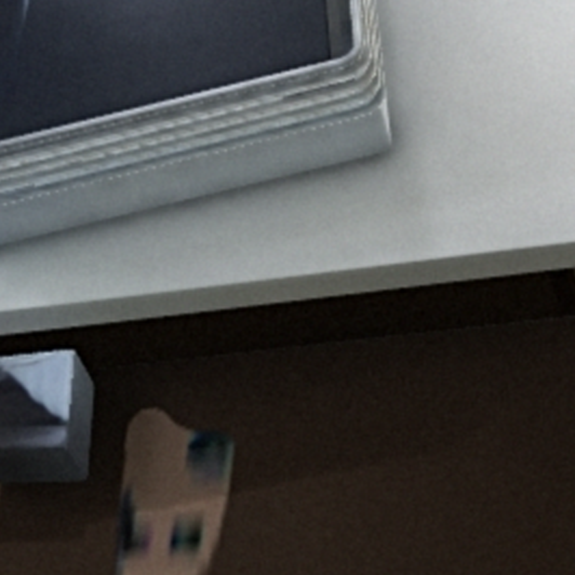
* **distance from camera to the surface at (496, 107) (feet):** 4.4
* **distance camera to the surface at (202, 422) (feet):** 4.4
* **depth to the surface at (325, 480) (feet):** 4.2
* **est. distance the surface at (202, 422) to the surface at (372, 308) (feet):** 0.4
